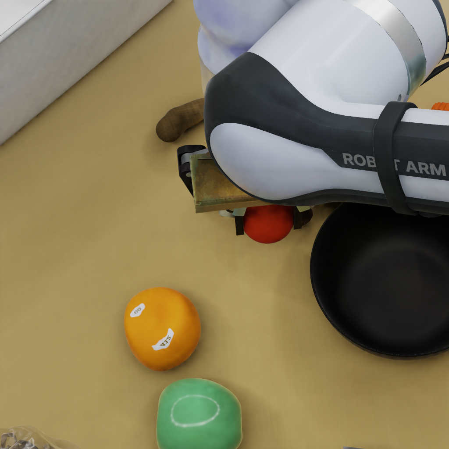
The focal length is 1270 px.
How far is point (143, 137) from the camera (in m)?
1.29
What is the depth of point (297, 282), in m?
1.21
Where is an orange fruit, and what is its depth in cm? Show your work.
Location: (158, 310)
Edges: (143, 290), (180, 363)
Size in the image = sqrt((180 - 143)^2 + (363 - 290)^2) = 82 px
Physical size: about 7.5 cm
Distance from the camera = focal length * physical size / size in the image = 1270 * 7.5 / 82 = 116.2 cm
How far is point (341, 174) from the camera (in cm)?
74.2
